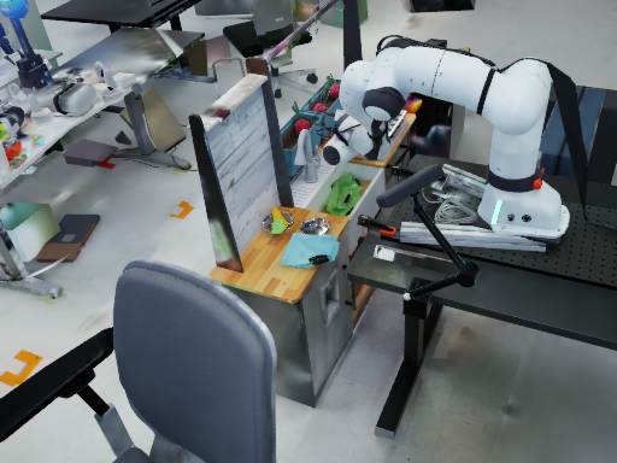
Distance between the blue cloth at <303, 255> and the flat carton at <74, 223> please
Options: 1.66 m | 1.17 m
1.66 m
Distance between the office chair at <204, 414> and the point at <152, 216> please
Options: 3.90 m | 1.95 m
1.95 m
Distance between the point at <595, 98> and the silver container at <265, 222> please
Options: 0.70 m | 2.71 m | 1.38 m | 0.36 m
1.38 m
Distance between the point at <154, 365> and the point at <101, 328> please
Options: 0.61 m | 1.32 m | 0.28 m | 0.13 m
1.32 m
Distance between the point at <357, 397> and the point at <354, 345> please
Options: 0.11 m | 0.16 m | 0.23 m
0.23 m
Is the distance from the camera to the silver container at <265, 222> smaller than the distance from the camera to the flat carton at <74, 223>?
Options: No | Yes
Yes
